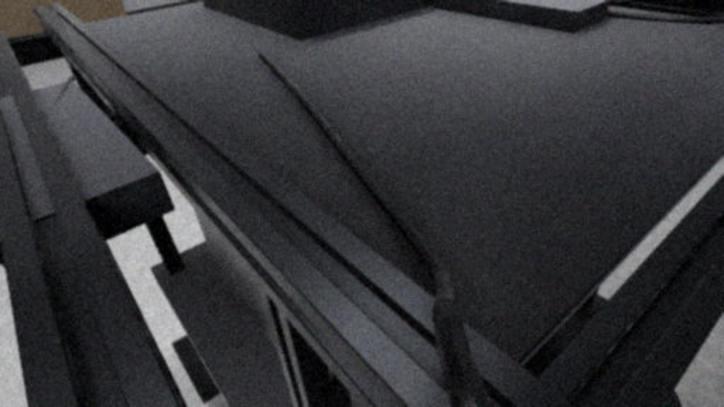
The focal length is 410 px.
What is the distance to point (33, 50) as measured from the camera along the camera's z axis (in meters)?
0.537

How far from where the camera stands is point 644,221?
0.184 m

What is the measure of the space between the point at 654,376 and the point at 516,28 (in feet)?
1.268

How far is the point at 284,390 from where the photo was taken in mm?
617

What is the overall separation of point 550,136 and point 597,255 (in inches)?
4.01

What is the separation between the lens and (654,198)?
0.643 feet

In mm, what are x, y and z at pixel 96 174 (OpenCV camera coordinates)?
(-128, -14, 200)

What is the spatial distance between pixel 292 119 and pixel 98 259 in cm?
16.5

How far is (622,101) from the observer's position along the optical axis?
282 mm

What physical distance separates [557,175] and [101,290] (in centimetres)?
20.7

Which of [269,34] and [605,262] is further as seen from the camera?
[269,34]

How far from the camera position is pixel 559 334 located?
670 millimetres

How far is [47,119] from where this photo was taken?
0.837ft

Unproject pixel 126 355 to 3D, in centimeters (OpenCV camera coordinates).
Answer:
(-6.5, 4.2, 11.4)

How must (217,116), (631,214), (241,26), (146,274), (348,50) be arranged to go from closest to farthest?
1. (631,214)
2. (217,116)
3. (348,50)
4. (241,26)
5. (146,274)

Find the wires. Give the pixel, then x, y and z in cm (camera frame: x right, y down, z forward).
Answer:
(453, 337), at (1.8, 2.6, 8.2)

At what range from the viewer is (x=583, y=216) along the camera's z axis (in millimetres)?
188
